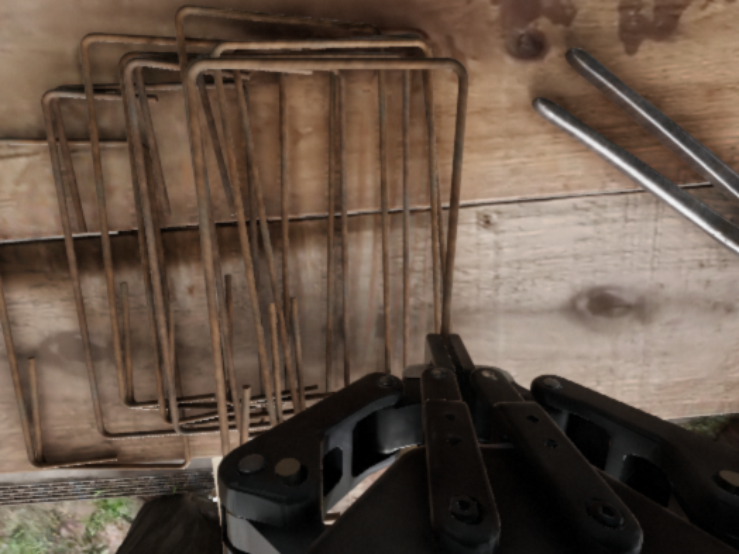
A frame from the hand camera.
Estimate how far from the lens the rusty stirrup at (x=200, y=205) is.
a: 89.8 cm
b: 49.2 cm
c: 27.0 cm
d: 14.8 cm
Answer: d
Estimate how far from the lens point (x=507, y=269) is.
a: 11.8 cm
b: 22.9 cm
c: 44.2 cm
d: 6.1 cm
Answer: b
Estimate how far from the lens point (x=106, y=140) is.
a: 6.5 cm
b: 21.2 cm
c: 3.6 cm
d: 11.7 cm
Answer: b
